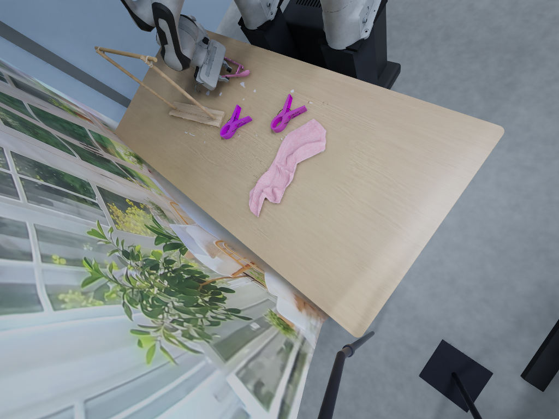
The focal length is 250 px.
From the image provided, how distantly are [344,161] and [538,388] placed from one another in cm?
128.8

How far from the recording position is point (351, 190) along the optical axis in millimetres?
816

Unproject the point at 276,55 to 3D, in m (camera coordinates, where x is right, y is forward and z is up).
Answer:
(-0.013, 1.040, 0.641)

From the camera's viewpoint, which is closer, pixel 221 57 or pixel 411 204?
pixel 411 204

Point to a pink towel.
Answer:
(314, 141)

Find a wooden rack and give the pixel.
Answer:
[218, 117]

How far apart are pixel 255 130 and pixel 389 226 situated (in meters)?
0.627

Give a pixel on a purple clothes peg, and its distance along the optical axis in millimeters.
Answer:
(286, 118), 933 millimeters

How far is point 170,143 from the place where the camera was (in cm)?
120.8

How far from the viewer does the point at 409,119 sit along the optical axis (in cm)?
78.2

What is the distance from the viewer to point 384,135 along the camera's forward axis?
0.805 metres

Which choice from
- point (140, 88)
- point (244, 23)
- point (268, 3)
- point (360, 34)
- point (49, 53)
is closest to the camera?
point (360, 34)

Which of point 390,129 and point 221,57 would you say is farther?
point 221,57

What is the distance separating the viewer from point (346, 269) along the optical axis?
30.69 inches

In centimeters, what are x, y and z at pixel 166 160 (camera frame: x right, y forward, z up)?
(-54.4, 119.9, 23.5)

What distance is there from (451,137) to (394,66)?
0.957 metres

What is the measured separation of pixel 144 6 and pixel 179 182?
0.699 m

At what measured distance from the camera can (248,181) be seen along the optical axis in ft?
3.235

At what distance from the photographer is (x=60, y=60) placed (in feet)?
5.267

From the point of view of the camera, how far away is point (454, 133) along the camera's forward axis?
2.380 feet
